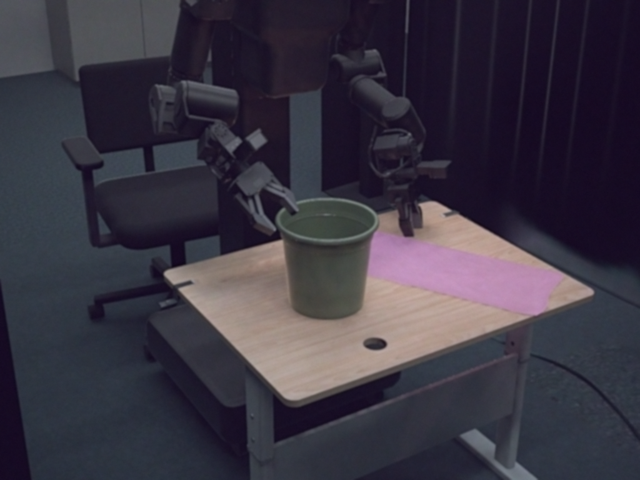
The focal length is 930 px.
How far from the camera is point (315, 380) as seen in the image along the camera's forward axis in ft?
5.800

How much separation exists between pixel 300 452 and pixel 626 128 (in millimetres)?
1735

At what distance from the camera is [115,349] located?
301.1 centimetres

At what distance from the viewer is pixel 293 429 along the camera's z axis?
2.640 meters

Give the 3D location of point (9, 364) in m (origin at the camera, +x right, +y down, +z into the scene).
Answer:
(-0.137, 0.055, 0.410)

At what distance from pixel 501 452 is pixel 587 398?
1.536 ft

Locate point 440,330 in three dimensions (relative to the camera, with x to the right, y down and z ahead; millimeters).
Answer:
(250, 188, 1934)

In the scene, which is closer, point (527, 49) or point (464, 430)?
point (464, 430)

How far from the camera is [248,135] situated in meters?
2.410

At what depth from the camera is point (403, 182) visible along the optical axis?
2231mm

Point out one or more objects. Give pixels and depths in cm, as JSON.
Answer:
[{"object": "pink rectangular sheet", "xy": [477, 269], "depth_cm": 217.5}, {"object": "green plastic bin", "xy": [316, 232], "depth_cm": 206.7}]

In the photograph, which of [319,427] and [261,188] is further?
[319,427]

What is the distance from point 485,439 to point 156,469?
89.9 cm

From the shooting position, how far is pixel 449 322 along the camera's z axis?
196.1 cm

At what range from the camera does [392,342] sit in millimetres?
1892

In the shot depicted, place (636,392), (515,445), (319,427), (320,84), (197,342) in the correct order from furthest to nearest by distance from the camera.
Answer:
(636,392) → (197,342) → (515,445) → (320,84) → (319,427)

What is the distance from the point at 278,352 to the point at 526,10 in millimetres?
2021

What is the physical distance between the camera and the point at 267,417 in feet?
6.259
